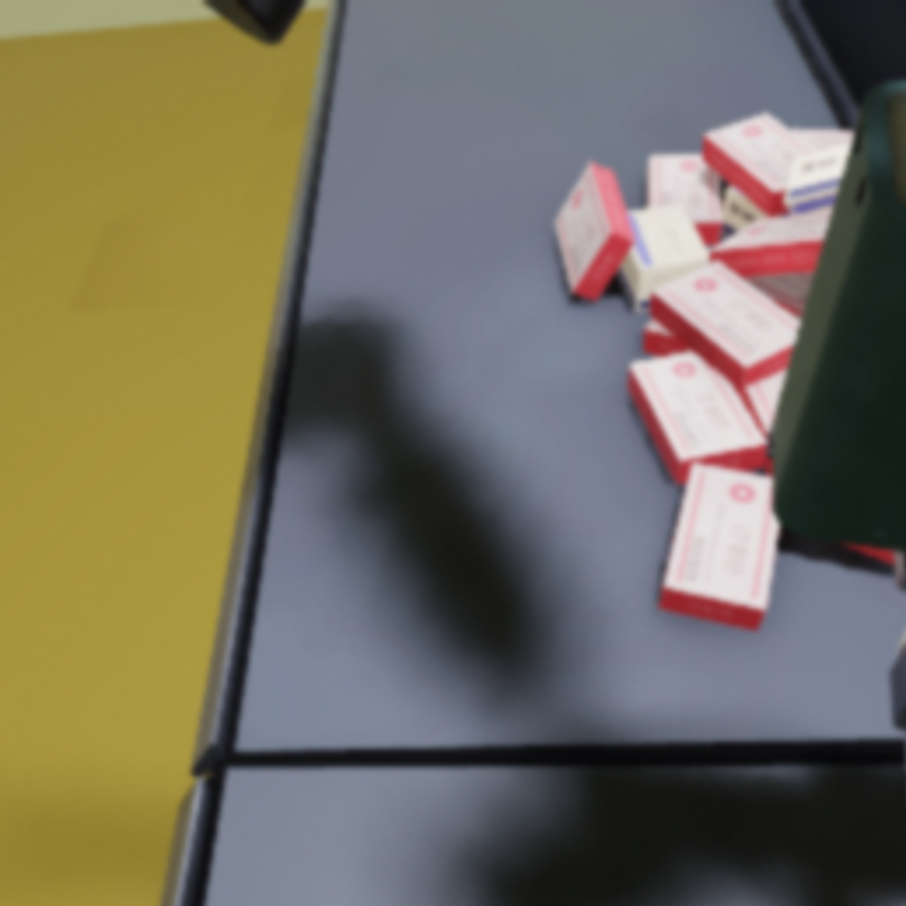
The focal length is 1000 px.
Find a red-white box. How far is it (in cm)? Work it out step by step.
Pixel: (704, 306)
Opposite edges: (698, 356), (753, 286)
Apparent size = √((753 − 698)² + (356 − 286)²) = 89 px
True size ≈ 4.4 cm
Distance from the camera = focal length × true size / apparent size = 1000 × 4.4 / 89 = 49.4 cm
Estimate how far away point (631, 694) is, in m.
0.371
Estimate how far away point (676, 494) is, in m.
0.432
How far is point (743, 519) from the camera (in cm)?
39.9
